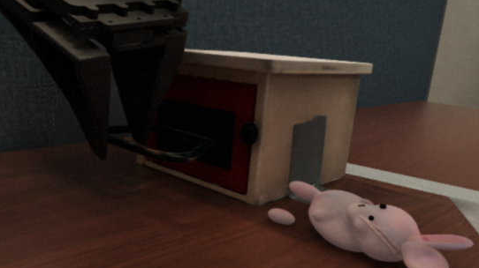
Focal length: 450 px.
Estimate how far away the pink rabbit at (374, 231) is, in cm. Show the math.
Physical size ≈ 3.0 cm
Edge pixels: (366, 254), (384, 204)
Size in the image = √((384 − 366)² + (254 − 204)²) = 53 px
Distance from the camera = focal length × physical size / size in the image = 450 × 3.0 / 53 = 25.5 cm
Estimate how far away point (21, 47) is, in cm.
41.0
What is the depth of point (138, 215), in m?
0.30
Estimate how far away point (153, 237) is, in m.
0.27
